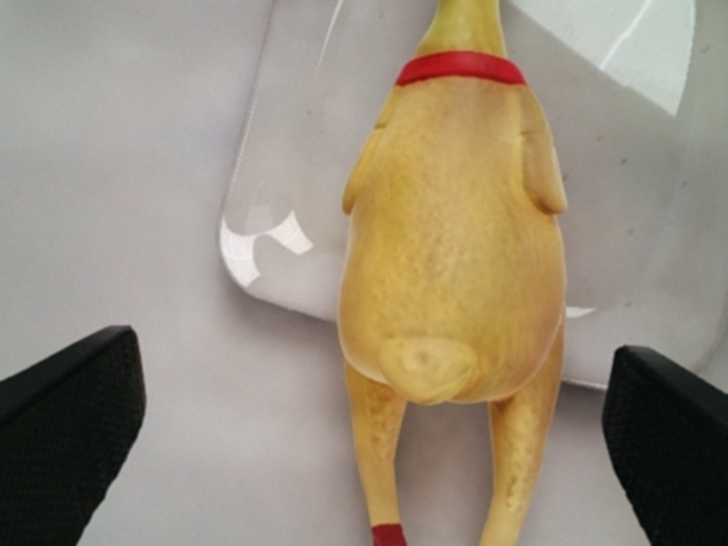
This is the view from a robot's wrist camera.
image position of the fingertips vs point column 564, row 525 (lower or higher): Higher.
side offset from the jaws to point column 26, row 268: 210 millimeters to the left.
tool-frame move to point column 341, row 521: 17 millimeters to the left, 158 millimeters down, 110 millimeters forward.
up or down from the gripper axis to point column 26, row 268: Down.
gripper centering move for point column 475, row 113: 33 millimeters to the right, 38 millimeters up.
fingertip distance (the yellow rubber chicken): 78 millimeters.
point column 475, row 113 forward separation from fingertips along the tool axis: 108 millimeters.
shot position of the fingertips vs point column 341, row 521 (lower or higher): Higher.
